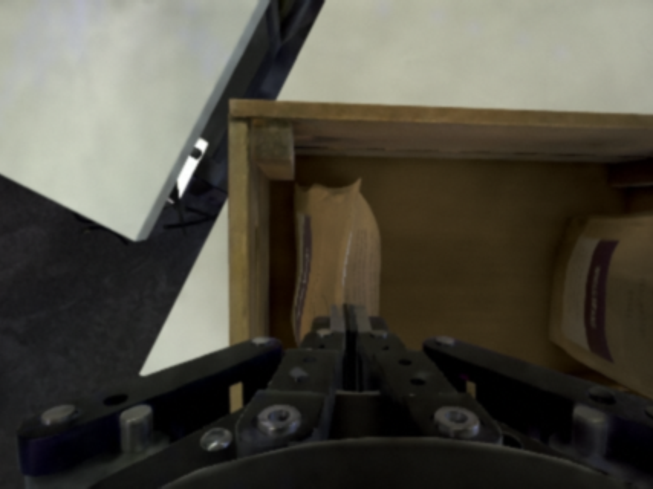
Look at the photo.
measured depth of the spot at [136, 58] - 12 inches.
the spot at [159, 45]/the brown paper bag near [338, 216] farther from lens - The spot at [159, 45].
camera distance the spot at [454, 332] minus the spot at [178, 411] - 10 inches.
